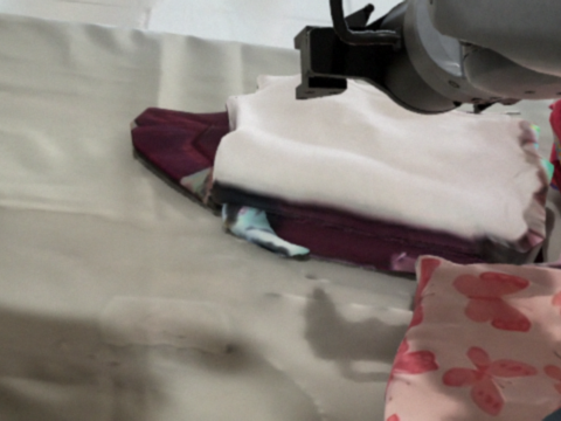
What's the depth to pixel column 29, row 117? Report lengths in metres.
1.32 m

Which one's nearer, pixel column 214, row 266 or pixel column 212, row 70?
Pixel column 214, row 266

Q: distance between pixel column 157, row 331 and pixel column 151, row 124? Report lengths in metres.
0.28 m

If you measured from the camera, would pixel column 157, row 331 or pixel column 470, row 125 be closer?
Pixel column 157, row 331

